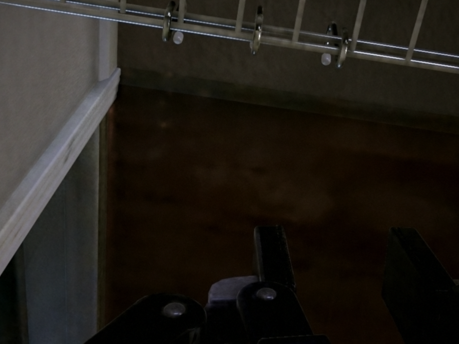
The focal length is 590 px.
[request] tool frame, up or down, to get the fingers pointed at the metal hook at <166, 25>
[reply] up
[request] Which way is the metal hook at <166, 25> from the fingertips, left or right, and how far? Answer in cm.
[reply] 6.0 cm to the left
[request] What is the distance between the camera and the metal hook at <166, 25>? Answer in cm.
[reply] 30.3 cm
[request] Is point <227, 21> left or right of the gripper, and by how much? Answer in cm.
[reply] 2.9 cm to the left
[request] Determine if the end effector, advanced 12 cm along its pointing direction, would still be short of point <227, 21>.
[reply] yes
